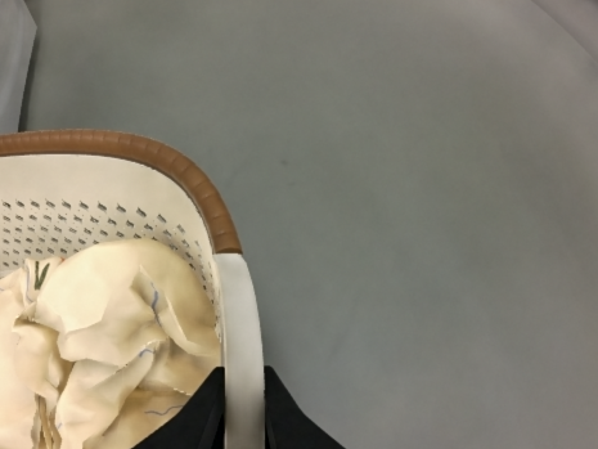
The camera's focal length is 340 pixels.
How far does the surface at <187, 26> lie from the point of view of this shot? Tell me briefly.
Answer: I'd say 490 millimeters.
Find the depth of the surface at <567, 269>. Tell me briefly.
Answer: About 364 millimeters.
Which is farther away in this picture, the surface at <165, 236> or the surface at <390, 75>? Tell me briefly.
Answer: The surface at <390, 75> is farther.
